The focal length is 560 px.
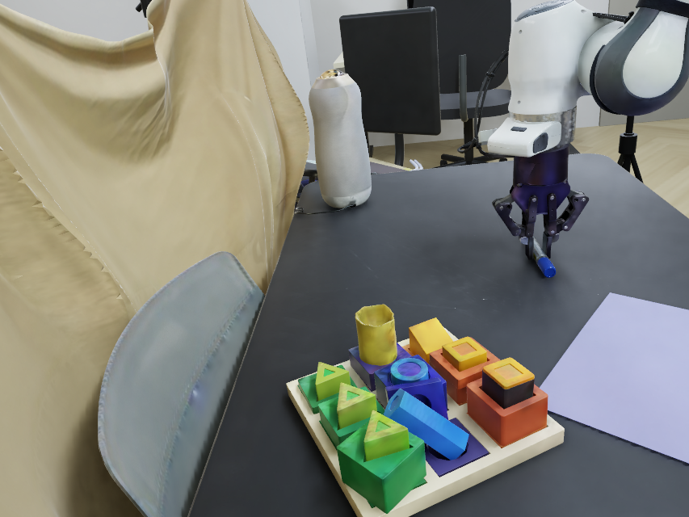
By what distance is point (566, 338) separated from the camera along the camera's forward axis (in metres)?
0.68

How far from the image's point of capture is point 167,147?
100.8 cm

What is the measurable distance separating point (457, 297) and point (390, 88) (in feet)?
5.29

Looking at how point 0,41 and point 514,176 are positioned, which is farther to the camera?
point 514,176

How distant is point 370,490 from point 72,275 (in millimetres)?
432

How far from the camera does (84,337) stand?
689 millimetres

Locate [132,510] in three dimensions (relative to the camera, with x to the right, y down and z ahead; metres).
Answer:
(-0.283, 0.337, 0.741)

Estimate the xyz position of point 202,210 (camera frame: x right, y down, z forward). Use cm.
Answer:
(-27.0, -9.1, 105.2)

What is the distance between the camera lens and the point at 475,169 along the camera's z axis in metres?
1.29

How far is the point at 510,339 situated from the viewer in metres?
0.69

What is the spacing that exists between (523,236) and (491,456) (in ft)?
1.38

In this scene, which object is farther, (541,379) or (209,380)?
(209,380)

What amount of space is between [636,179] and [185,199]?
87.6 centimetres

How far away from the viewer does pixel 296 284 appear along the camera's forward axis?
2.920ft

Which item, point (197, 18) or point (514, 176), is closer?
point (514, 176)

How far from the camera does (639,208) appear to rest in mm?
992

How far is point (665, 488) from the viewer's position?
0.48 metres

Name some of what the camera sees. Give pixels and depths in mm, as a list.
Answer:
- yellow block [472, 355]: 575 mm
- red hollow block [506, 425]: 511 mm
- golden yellow cylinder [367, 321]: 628 mm
- green block [381, 485]: 455 mm
